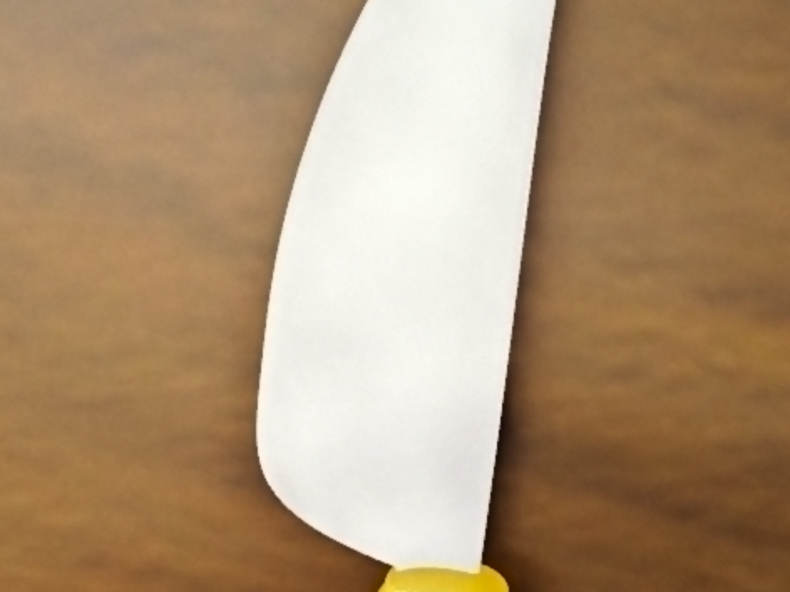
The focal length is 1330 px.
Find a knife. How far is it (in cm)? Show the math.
Location: (446, 56)
Endpoints: (256, 431), (496, 439)
Apparent size = sqrt((496 - 256)**2 + (439 - 431)**2) = 240 px
Physical size ~ 2.5 cm
Distance from the camera = focal length * physical size / apparent size = 1330 * 2.5 / 240 = 13.9 cm
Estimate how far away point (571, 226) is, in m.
0.137
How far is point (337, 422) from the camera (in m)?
0.139
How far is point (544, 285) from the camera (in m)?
0.139
